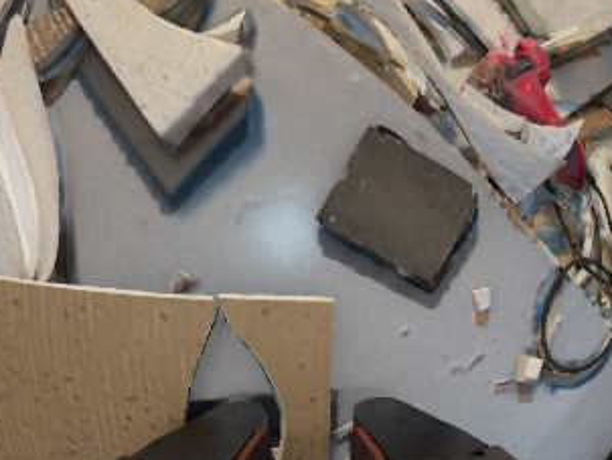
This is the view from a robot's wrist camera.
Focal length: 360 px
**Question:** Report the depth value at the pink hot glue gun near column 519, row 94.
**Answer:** around 20.3 cm

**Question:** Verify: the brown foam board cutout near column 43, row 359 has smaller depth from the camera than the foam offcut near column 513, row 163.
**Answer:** yes

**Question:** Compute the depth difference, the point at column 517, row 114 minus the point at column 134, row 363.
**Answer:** around 6.2 cm

